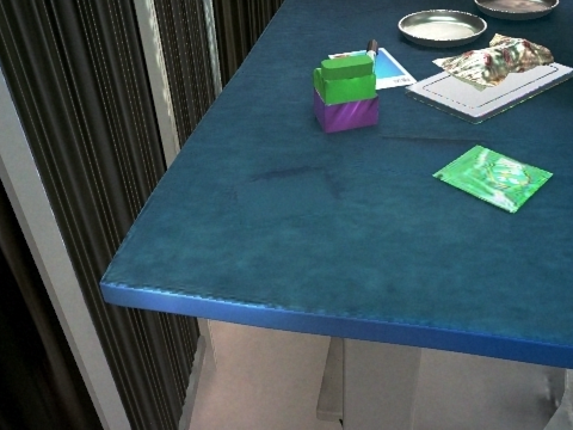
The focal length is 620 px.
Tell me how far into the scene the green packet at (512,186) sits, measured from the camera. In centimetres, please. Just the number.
64.5
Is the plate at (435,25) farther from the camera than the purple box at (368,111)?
Yep
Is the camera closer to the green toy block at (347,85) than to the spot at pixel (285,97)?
Yep
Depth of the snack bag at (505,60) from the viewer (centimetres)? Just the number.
80.8
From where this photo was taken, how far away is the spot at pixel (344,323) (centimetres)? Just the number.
51.9
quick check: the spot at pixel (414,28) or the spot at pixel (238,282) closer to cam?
spot at pixel (238,282)
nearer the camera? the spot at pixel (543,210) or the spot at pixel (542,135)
spot at pixel (543,210)
